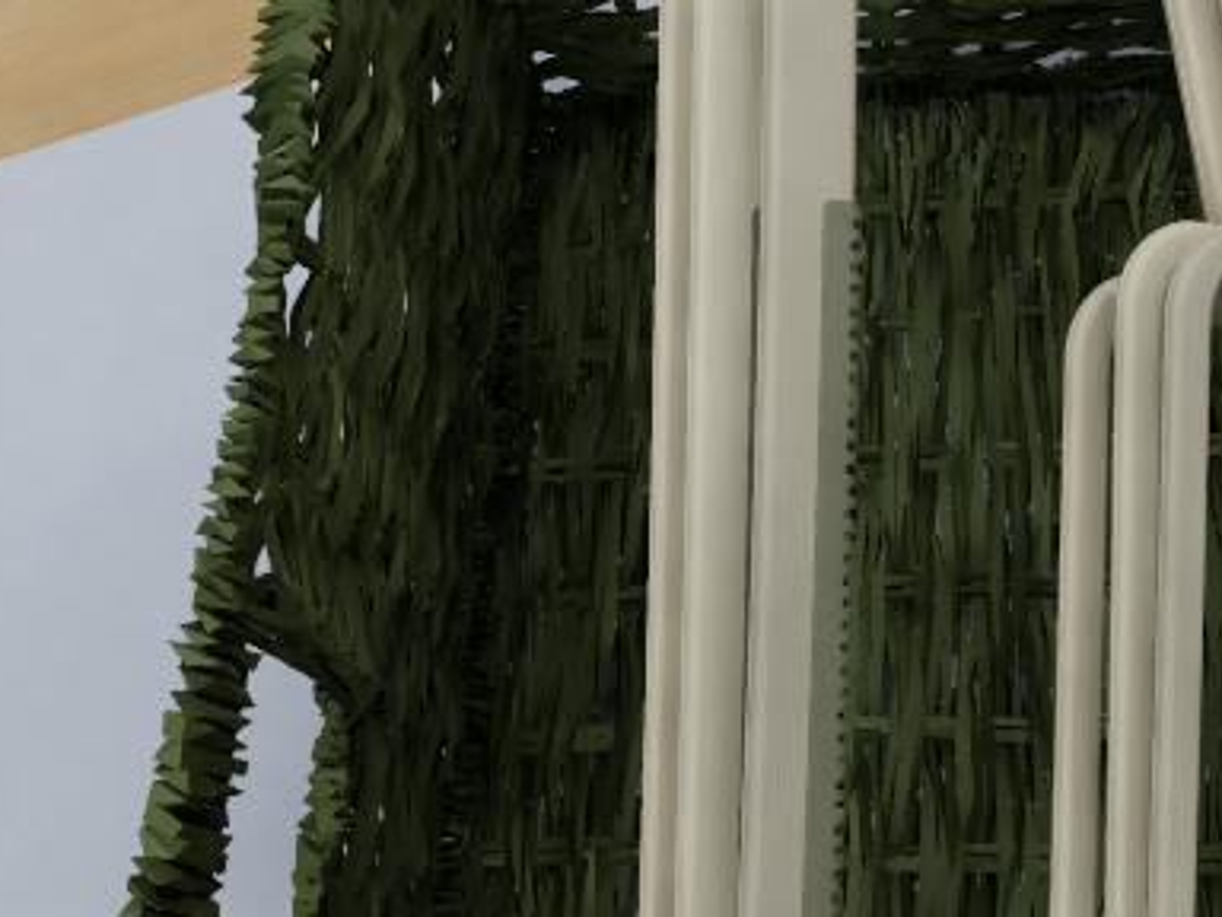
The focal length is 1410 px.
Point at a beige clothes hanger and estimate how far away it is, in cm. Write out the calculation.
Location: (809, 202)
Edges: (754, 457), (855, 460)
Size in the image = √((855 − 754)² + (460 − 457)²) = 101 px
Physical size ≈ 1.2 cm
Depth = focal length × physical size ÷ size in the image = 1410 × 1.2 ÷ 101 = 16.8 cm
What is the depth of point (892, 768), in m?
0.256
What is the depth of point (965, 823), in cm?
25.2
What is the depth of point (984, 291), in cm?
28.3
